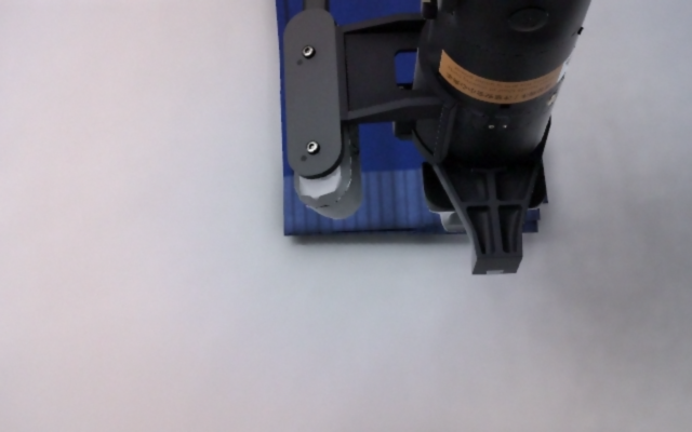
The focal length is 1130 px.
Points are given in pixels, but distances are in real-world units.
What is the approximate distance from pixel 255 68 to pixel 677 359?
0.960 ft

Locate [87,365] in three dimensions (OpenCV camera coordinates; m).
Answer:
(-0.144, 0.083, 0.628)

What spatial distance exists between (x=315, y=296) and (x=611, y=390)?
174 mm

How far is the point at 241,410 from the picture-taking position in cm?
62.6

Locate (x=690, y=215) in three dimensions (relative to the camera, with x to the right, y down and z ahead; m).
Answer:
(0.199, 0.000, 0.652)

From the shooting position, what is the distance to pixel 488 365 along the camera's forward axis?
2.080ft

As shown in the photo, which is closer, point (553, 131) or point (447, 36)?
point (447, 36)

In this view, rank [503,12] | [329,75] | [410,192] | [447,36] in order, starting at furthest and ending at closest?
[410,192]
[329,75]
[447,36]
[503,12]

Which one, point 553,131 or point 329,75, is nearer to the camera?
point 329,75

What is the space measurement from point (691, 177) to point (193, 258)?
0.29m

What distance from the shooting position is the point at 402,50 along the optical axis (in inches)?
18.55

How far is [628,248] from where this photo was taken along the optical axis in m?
0.65

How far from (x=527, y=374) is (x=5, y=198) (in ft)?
1.02

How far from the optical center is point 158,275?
2.091 ft

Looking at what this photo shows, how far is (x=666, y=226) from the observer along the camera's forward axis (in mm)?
651

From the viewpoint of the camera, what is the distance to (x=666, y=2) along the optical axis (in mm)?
674

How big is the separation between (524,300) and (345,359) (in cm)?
10.7

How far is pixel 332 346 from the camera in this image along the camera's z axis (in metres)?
0.63

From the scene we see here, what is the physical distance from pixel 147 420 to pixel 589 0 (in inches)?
13.86

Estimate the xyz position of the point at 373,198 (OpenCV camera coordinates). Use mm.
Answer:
(15, -10, 631)

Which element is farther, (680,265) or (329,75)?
(680,265)

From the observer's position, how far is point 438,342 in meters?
0.64

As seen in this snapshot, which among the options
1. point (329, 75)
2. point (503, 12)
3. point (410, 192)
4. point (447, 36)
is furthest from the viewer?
point (410, 192)
